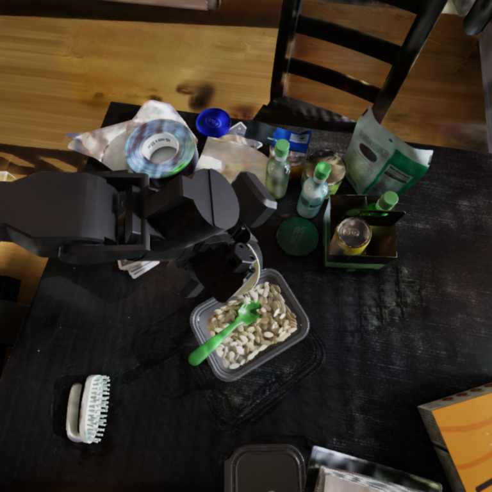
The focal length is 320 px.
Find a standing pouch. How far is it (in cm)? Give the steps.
Position in the image: (386, 154)
Edge pixels: (351, 140), (412, 185)
Apparent size = sqrt((412 - 351)^2 + (185 - 140)^2) = 76 px
Actual size ≈ 13.9 cm
Distance from the camera = focal length * actual size / apparent size = 320 * 13.9 / 76 = 58.5 cm
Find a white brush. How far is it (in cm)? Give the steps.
Position in the image: (92, 414)
Edge pixels: (68, 405), (107, 410)
Apparent size = sqrt((107 - 68)^2 + (410 - 405)^2) = 39 px
Actual size ≈ 6.8 cm
Distance from the camera = focal length * actual size / apparent size = 320 * 6.8 / 39 = 55.8 cm
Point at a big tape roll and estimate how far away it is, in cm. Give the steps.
Position in the image: (157, 135)
Edge pixels: (129, 166), (194, 137)
Apparent size = sqrt((194 - 129)^2 + (166 - 137)^2) = 71 px
Actual size ≈ 15.3 cm
Distance from the camera = focal length * actual size / apparent size = 320 * 15.3 / 71 = 69.0 cm
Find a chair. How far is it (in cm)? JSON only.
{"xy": [295, 24], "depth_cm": 92.5}
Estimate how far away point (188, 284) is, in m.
0.421
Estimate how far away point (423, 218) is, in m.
0.678
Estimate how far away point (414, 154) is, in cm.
50.3
